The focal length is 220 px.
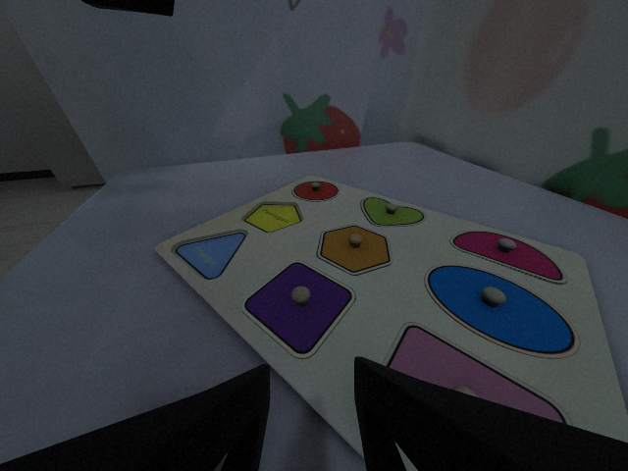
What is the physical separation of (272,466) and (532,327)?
0.543ft

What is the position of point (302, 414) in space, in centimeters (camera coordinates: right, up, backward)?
(-0.6, -8.8, -10.7)

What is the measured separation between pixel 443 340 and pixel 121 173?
504 millimetres

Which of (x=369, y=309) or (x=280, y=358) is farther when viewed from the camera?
(x=369, y=309)

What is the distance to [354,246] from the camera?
200 mm

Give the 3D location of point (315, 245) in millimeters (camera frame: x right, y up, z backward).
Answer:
(1, -10, -204)

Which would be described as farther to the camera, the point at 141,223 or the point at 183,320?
the point at 141,223

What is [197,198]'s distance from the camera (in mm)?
295

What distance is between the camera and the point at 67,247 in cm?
21.2

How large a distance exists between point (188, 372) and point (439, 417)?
0.456 ft

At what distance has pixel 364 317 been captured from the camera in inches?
5.64

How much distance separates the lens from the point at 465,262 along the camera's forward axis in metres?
0.184

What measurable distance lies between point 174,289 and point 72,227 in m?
0.181

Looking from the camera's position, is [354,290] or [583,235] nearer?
[354,290]

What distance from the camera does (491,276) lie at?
171 millimetres

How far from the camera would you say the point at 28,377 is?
121mm

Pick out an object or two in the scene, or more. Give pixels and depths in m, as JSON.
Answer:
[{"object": "shape puzzle board", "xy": [230, 257], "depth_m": 0.195}]

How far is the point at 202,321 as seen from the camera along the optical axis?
0.484 feet
